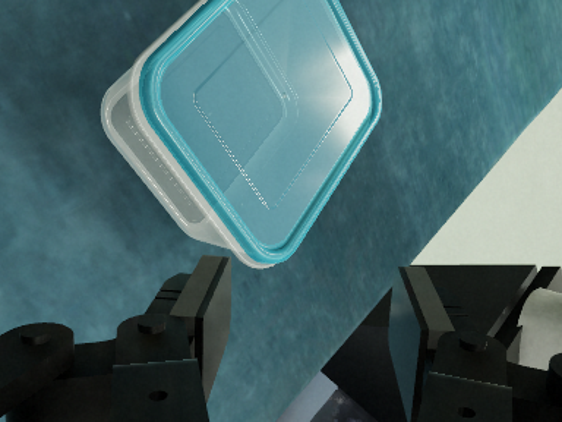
Tell me if the point at <150, 339> is beyond 6.8 centimetres from the camera.
=> yes
How far away from the viewer does the teal lid near <287, 137> sit?
=> approx. 31.0 centimetres
The point at <534, 408> — depth?
=> approx. 10.6 centimetres
